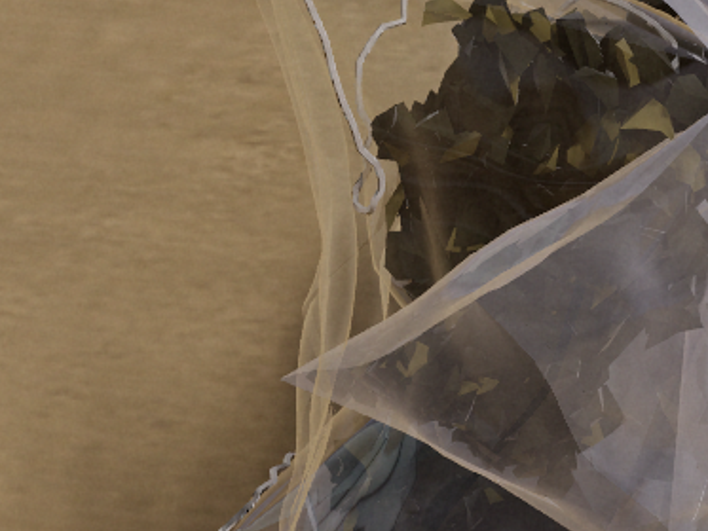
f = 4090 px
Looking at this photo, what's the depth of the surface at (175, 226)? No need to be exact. ~47 cm
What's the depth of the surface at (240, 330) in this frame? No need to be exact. ~47 cm
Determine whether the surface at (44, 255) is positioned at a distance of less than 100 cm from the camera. yes
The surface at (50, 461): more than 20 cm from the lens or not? yes
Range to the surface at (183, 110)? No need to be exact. ~48 cm
